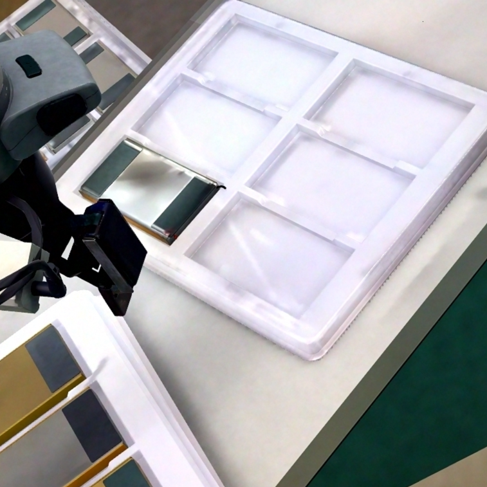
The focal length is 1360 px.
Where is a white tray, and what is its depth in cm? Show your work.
Location: (350, 121)
Endpoints: (176, 285), (370, 47)
Size in the image = √((370 − 176)² + (285 − 47)²) = 307 px
Physical size ≈ 25.8 cm
Distance = focal length × physical size / size in the image = 1360 × 25.8 / 307 = 114.3 cm
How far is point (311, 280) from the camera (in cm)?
102.3
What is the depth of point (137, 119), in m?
1.192
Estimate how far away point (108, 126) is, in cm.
120.1
